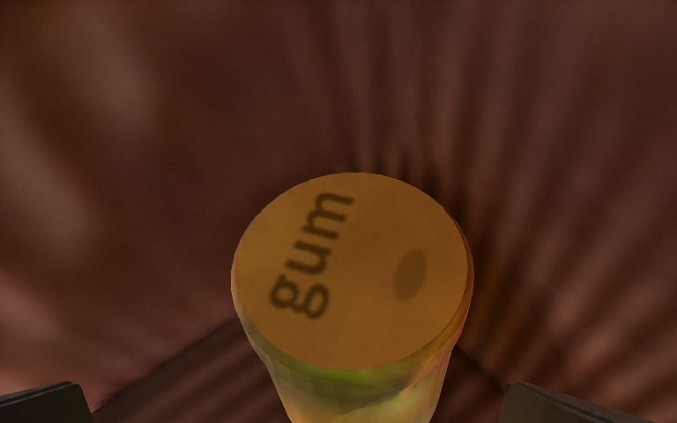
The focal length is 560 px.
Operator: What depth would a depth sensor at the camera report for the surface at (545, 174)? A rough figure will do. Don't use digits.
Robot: thirteen centimetres
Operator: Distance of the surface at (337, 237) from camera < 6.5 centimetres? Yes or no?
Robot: no
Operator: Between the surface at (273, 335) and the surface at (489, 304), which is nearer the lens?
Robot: the surface at (273, 335)
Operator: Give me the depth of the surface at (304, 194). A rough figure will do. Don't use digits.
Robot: seventeen centimetres
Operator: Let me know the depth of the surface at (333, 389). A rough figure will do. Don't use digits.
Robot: fourteen centimetres
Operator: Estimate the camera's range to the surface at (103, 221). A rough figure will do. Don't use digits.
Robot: fifteen centimetres
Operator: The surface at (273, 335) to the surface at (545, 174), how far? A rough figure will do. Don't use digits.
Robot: eight centimetres
